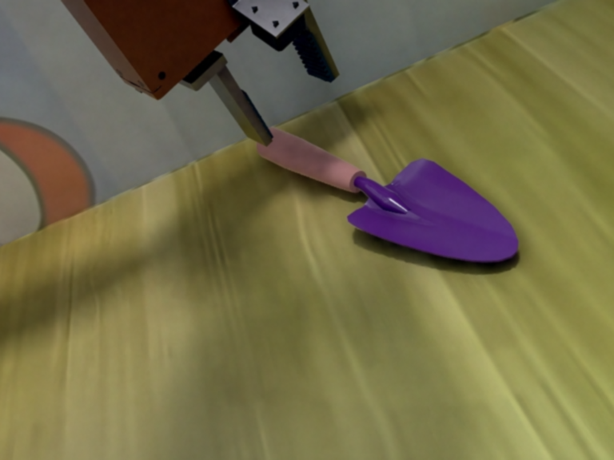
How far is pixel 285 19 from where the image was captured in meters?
0.387

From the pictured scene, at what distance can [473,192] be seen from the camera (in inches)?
16.19

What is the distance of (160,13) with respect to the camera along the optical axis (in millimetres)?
371

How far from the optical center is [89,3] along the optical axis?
34.6cm

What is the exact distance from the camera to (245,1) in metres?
0.395

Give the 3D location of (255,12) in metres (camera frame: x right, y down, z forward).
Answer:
(-0.028, -0.120, 0.391)

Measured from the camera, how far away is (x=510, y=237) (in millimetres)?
381

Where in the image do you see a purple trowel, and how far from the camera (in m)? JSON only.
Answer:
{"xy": [471, 222], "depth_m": 0.403}

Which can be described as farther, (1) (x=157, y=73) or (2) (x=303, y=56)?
(2) (x=303, y=56)

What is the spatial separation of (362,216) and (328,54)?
0.114 m

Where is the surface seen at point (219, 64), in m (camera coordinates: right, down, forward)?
(-0.051, -0.096, 0.410)

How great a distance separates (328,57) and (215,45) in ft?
0.318

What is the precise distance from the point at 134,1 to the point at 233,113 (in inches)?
4.53

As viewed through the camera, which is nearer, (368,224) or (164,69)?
(164,69)

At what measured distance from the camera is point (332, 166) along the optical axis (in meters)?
0.463

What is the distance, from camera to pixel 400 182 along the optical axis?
44.8cm
